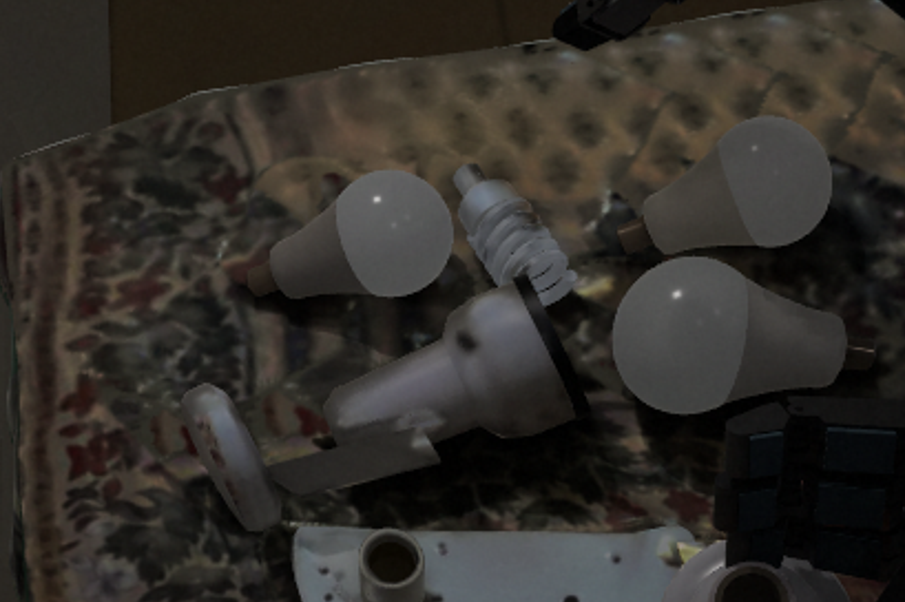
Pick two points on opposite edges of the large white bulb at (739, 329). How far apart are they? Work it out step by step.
Real size ≈ 8.8 cm
Edges: (725, 263), (753, 396)
Size in pixels = √((753 - 725)² + (396 - 263)²) = 136 px
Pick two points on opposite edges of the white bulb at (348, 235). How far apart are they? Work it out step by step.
Real size ≈ 7.3 cm
Edges: (348, 185), (350, 291)
Size in pixels = √((350 - 348)² + (291 - 185)²) = 106 px
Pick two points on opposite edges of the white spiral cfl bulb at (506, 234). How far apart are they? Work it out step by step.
Real size ≈ 5.0 cm
Edges: (478, 254), (538, 214)
Size in pixels = √((538 - 478)² + (254 - 214)²) = 72 px
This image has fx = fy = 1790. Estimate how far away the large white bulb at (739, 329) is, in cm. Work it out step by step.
Distance from the camera = focal length × real size / size in pixels = 1790 × 8.8 / 136 = 115.8 cm
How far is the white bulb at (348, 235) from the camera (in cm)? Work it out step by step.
Distance from the camera = focal length × real size / size in pixels = 1790 × 7.3 / 106 = 123.3 cm
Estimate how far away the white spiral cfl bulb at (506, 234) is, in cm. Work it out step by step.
Distance from the camera = focal length × real size / size in pixels = 1790 × 5.0 / 72 = 124.3 cm
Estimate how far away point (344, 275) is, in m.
1.233
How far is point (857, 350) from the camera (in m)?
1.176
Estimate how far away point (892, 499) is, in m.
0.805
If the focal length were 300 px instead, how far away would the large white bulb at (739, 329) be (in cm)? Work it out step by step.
Distance from the camera = focal length × real size / size in pixels = 300 × 8.8 / 136 = 19.4 cm
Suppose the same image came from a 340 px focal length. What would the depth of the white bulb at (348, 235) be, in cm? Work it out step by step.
Distance from the camera = focal length × real size / size in pixels = 340 × 7.3 / 106 = 23.4 cm
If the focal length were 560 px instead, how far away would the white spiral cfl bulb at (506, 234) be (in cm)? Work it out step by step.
Distance from the camera = focal length × real size / size in pixels = 560 × 5.0 / 72 = 38.9 cm
